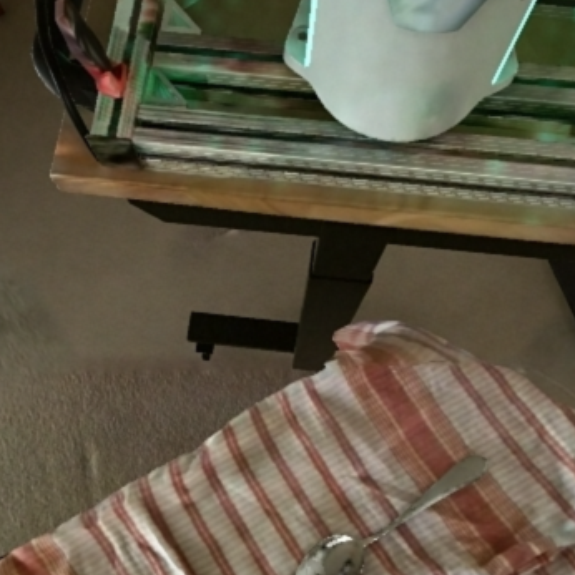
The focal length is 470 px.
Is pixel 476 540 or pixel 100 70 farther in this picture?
pixel 100 70

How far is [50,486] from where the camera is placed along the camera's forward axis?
1.099 metres

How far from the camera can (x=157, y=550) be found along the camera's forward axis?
360mm

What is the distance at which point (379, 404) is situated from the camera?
41.9 centimetres

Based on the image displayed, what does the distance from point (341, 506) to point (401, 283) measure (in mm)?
1010

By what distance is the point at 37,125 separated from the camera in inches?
58.77

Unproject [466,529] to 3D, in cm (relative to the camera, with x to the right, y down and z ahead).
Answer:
(15.4, 21.0, 38.0)

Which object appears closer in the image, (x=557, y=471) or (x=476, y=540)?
(x=476, y=540)

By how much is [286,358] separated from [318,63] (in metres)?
0.919

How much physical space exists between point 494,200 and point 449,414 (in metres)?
0.194

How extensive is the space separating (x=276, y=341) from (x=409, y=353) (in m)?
0.730

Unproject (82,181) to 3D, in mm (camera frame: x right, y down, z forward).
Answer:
(-192, -92, 453)

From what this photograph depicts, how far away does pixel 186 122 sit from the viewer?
0.431 m

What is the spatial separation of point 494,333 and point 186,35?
3.644 ft

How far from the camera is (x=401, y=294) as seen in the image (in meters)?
1.328

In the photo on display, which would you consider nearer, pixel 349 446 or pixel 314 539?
pixel 314 539

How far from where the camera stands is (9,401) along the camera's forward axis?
1.177 meters

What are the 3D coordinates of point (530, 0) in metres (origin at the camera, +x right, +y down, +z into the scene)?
(0.158, -0.180, 0.361)

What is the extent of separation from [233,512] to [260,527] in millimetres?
26

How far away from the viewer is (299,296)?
131.6 cm

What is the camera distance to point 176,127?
44.0 cm
